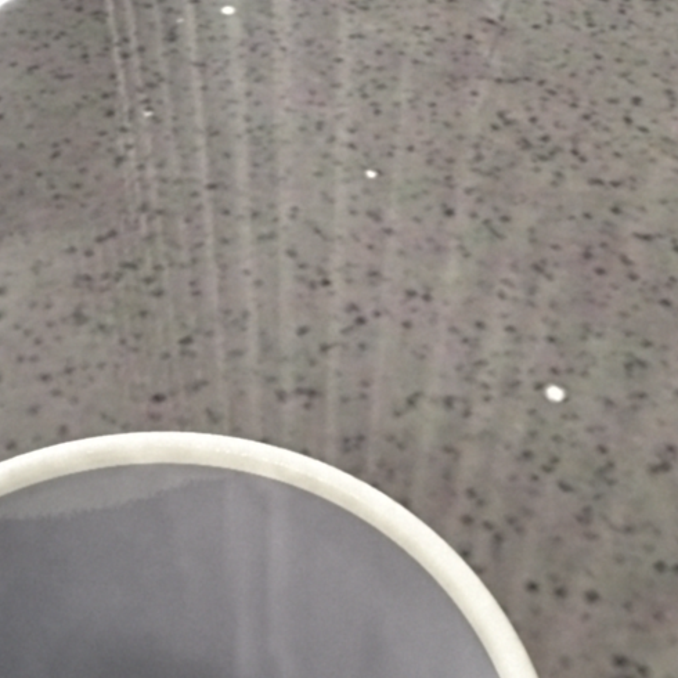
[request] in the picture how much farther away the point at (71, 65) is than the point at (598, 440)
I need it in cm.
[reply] 9.0
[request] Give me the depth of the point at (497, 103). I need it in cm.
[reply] 32.9
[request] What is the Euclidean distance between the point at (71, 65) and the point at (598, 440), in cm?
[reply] 19.7
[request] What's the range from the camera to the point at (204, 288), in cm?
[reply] 27.6
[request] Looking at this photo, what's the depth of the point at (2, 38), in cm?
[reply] 34.6
